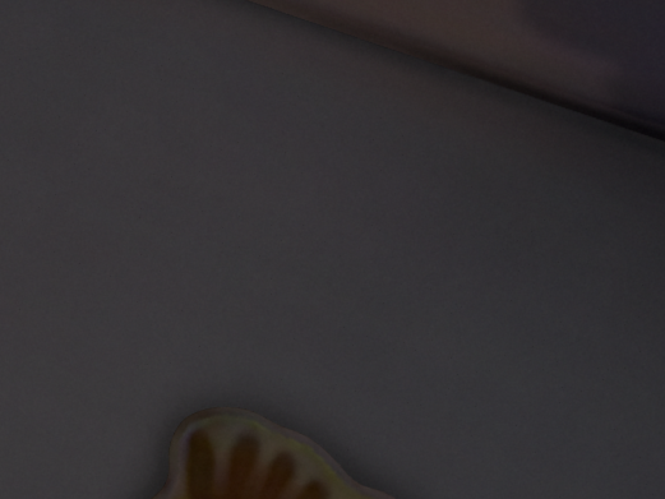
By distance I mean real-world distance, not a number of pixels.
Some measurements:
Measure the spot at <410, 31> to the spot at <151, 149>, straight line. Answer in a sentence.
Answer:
The spot at <151, 149> lies at a distance from the spot at <410, 31> of about 50 millimeters.
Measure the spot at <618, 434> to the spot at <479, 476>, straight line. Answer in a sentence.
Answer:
The spot at <479, 476> lies at a distance from the spot at <618, 434> of about 24 millimeters.
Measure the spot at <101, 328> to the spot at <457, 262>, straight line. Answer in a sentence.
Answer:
The spot at <457, 262> lies at a distance from the spot at <101, 328> of about 60 millimeters.
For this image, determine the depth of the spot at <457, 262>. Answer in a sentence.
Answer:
Judging by eye, the spot at <457, 262> is 197 millimeters from the camera.
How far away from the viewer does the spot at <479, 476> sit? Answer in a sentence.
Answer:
The z-distance from the camera to the spot at <479, 476> is 188 millimeters.
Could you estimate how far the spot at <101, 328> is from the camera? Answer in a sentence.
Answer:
The picture puts the spot at <101, 328> at a depth of 185 millimeters.
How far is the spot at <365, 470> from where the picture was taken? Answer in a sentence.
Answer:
From where the picture was taken, the spot at <365, 470> is about 185 millimeters away.
